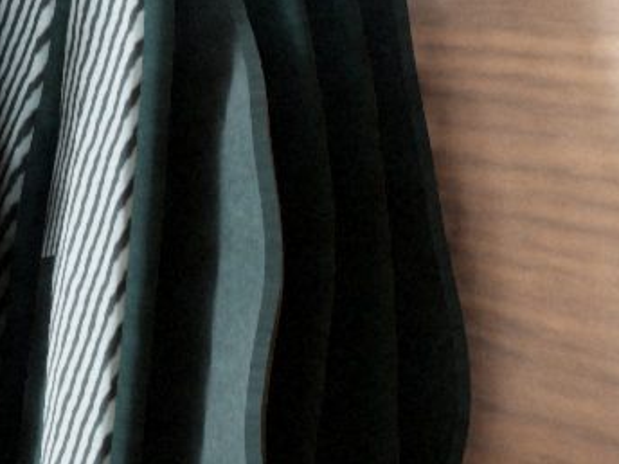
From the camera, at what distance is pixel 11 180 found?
0.13 m

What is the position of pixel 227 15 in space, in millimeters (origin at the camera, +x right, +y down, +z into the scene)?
(-9, -23, 126)

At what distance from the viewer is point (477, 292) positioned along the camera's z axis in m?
0.15

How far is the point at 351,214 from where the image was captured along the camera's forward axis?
13.2 centimetres

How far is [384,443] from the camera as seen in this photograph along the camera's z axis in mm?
125

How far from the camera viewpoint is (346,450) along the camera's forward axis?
0.13 metres

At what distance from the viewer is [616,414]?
0.13 metres

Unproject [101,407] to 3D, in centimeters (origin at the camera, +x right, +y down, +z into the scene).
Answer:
(-2.0, 1.7, 11.3)

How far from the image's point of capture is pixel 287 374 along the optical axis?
0.12 metres

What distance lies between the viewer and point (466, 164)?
5.93 inches

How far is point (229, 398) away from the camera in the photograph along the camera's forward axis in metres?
0.11

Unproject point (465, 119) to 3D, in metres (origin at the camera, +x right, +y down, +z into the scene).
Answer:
(0.019, -0.014, 0.152)
